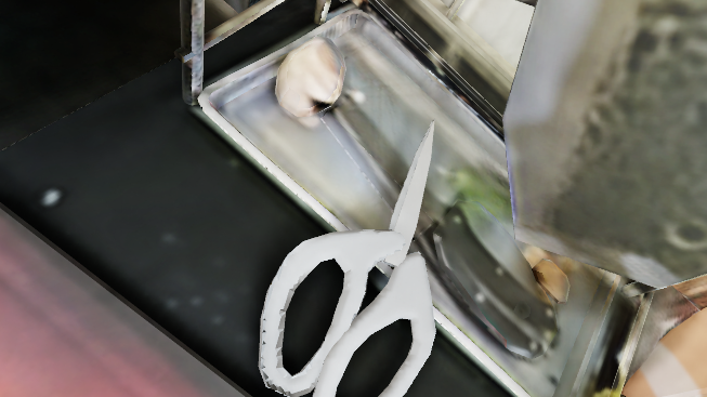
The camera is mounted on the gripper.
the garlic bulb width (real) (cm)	5.1
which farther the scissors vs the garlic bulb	garlic bulb
